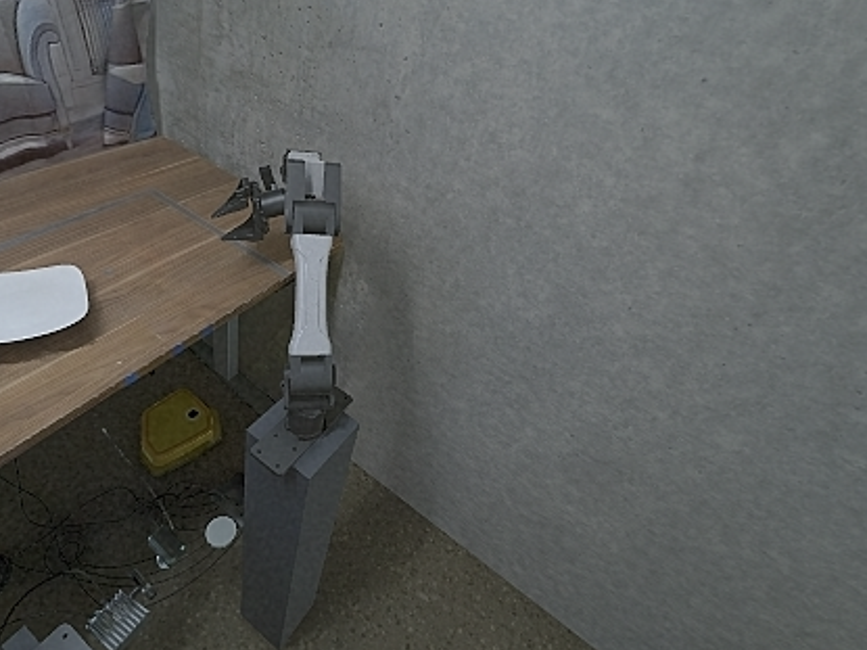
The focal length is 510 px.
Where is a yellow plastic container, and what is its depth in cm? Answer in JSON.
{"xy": [195, 429], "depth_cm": 172.8}
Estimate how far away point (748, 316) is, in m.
0.882
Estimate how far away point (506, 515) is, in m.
1.473
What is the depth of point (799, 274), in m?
0.814
